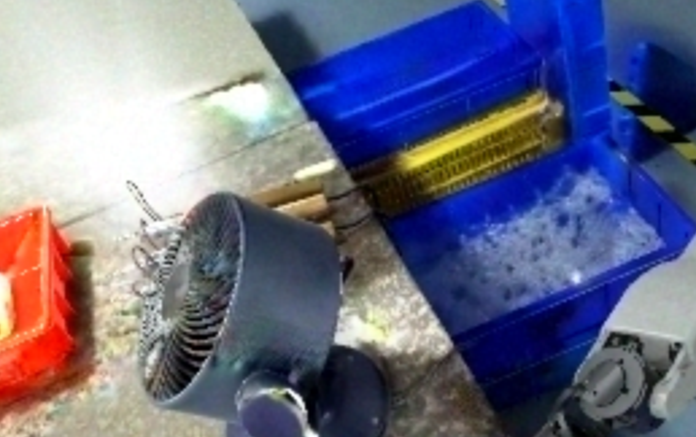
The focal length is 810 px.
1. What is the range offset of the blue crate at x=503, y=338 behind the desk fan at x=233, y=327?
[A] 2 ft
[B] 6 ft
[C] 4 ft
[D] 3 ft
[D]
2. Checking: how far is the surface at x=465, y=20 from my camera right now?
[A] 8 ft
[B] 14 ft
[A]
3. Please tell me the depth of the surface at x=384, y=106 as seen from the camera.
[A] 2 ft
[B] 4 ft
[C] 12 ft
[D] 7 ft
[D]
